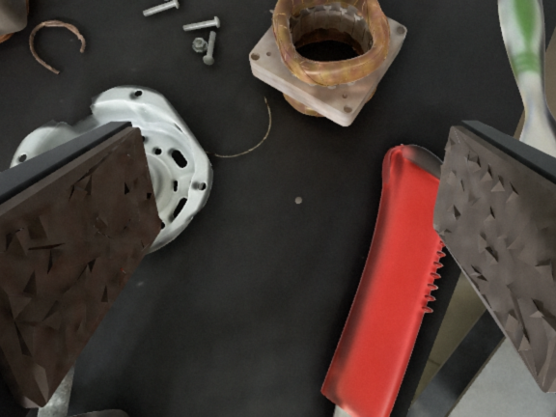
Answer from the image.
Query: How far does the camera sit from the red box cutter knife at pixel (363, 342)? Reply in plain English.
Result: I'd estimate 0.169 metres.
Query: Estimate the distance that separates the red box cutter knife at pixel (363, 342) and the copper wound motor stator at pixel (339, 83). Reply in plain English.
Result: Looks like 0.130 metres.
Query: Does the copper wound motor stator at pixel (339, 83) appear deeper in the image than the short curved copper wire at pixel (32, 35)? Yes or no?
Result: no
Query: What's the camera depth reading for pixel (412, 148)? Reply in plain English.
Result: About 0.192 metres from the camera.
Query: camera to pixel (196, 416) distance pls
Reply in plain English.
Result: Approximately 0.179 metres.
